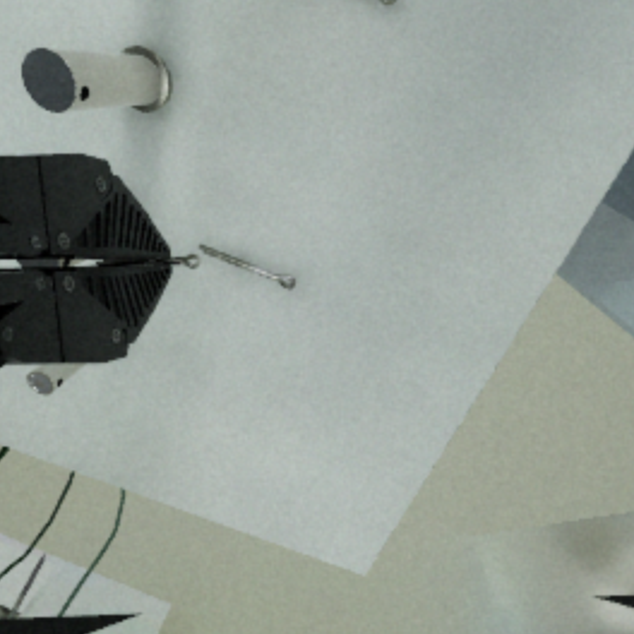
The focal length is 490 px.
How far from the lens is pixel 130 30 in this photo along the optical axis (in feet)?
0.750

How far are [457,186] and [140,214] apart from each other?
0.137 m

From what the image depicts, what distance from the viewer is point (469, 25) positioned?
0.656ft

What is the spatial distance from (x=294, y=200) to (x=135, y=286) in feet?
0.325

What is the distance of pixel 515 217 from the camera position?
8.90 inches

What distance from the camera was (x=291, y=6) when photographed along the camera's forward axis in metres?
0.211

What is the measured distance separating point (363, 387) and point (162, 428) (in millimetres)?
140

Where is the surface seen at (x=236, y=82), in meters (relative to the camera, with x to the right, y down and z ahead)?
(-0.034, -0.102, 0.228)

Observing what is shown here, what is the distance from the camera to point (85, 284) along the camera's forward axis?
0.481 feet

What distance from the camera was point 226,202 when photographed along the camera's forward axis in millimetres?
253

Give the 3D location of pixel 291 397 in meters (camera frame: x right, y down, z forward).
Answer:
(-0.014, 0.050, 0.296)

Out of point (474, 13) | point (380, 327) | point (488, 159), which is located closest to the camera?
point (474, 13)

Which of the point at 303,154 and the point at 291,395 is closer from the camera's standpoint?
the point at 303,154

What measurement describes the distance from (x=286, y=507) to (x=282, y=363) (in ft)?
0.382

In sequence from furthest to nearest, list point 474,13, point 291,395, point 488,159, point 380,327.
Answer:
point 291,395, point 380,327, point 488,159, point 474,13

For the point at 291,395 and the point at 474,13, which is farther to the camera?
the point at 291,395

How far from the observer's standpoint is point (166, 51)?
229mm

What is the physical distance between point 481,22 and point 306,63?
73mm

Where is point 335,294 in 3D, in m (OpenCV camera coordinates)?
(0.011, -0.011, 0.261)

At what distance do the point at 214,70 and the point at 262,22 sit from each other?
2.9 centimetres

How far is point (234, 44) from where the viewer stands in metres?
0.222

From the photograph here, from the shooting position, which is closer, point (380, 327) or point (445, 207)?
point (445, 207)

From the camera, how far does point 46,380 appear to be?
0.241 metres
